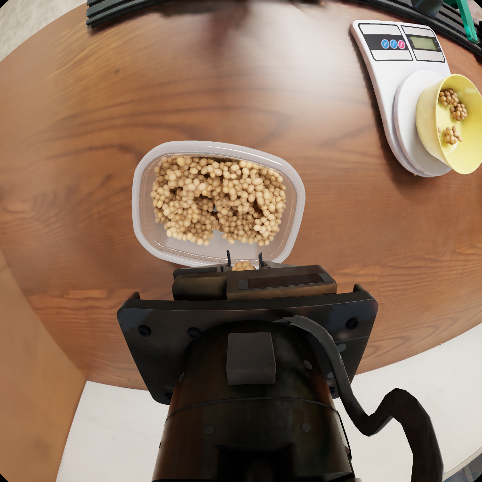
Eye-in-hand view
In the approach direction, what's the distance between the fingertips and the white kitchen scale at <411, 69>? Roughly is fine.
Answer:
Estimated 0.07 m.
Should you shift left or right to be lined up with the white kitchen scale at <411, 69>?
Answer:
Should be right.
